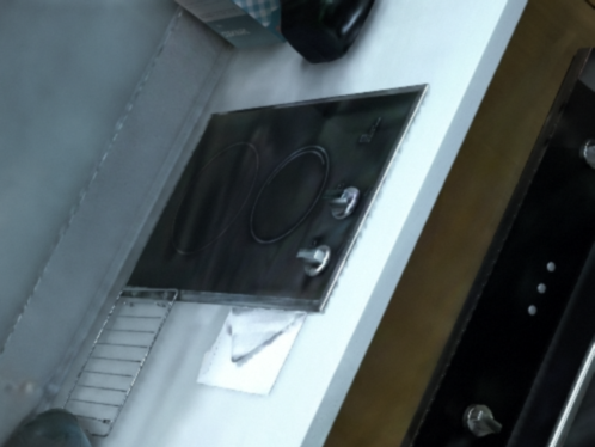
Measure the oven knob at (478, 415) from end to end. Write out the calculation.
Physical size: about 4.0 cm
Edges: (474, 404), (485, 436)
Size in pixels = sqrt((485 - 474)^2 + (436 - 404)^2) = 34 px
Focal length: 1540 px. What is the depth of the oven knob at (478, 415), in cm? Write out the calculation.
Distance = focal length * physical size / size in pixels = 1540 * 4.0 / 34 = 181.2 cm
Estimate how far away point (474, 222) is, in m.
1.829
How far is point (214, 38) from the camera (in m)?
2.340
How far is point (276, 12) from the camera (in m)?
2.212
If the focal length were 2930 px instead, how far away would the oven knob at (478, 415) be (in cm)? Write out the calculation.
Distance = focal length * physical size / size in pixels = 2930 * 4.0 / 34 = 344.7 cm
